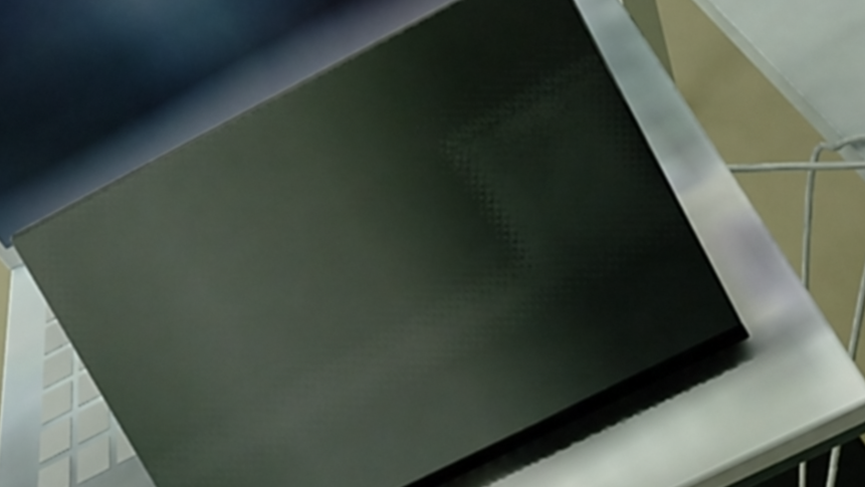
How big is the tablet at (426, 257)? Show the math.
Physical size ≈ 19.3 cm
Edges: (116, 420), (648, 142)
Size in the image = sqrt((648 - 116)^2 + (420 - 142)^2) = 600 px
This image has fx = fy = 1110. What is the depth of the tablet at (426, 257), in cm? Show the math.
Distance = focal length * physical size / size in the image = 1110 * 19.3 / 600 = 35.7 cm
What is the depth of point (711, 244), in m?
0.385
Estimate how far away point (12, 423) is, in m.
0.475
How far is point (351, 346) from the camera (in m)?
0.354
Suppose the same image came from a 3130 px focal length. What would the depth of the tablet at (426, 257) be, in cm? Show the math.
Distance = focal length * physical size / size in the image = 3130 * 19.3 / 600 = 100.7 cm
